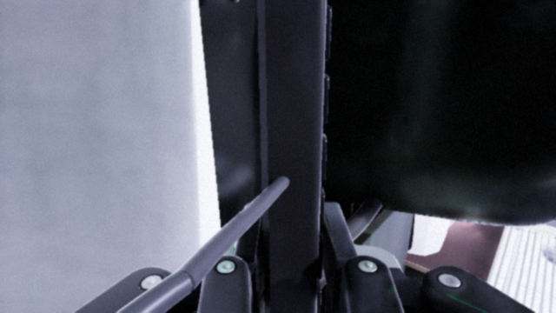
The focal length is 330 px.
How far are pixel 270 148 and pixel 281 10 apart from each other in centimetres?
3.3

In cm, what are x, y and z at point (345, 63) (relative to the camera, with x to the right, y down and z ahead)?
(12.5, -17.4, 61.4)

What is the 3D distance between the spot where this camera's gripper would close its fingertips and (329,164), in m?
0.618

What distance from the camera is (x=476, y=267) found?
3.660 ft

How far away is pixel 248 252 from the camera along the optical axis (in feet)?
0.319

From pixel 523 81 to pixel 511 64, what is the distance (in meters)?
0.031

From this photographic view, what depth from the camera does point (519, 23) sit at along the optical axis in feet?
1.518

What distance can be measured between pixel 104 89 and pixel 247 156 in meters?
0.514

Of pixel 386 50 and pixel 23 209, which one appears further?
pixel 386 50

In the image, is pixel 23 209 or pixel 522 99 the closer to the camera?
pixel 23 209

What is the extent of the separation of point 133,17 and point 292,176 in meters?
0.163

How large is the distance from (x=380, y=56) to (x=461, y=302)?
1.844ft

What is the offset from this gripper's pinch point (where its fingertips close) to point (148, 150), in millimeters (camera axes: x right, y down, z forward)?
(-92, -31, 88)

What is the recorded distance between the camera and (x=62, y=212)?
0.616 feet

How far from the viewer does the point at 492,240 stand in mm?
1256

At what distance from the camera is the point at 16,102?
0.527ft

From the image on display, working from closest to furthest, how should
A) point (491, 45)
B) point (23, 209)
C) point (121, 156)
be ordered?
point (23, 209) < point (121, 156) < point (491, 45)

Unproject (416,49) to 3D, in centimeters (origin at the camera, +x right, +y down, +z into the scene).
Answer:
(22.9, -17.6, 54.4)

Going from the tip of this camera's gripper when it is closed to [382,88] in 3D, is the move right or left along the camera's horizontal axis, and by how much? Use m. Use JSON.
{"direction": "right", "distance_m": 0.184}

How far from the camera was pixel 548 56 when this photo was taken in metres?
0.462

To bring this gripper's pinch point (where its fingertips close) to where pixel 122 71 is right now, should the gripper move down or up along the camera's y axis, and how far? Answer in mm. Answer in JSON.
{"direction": "up", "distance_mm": 78}

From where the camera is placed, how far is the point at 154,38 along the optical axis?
0.207m

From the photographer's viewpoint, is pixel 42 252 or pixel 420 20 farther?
pixel 420 20

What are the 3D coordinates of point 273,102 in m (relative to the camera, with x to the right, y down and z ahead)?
(-0.001, -0.014, 0.083)

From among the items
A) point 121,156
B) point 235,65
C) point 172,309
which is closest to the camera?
point 172,309

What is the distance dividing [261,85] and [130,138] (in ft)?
0.510

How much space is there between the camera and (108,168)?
0.203 metres
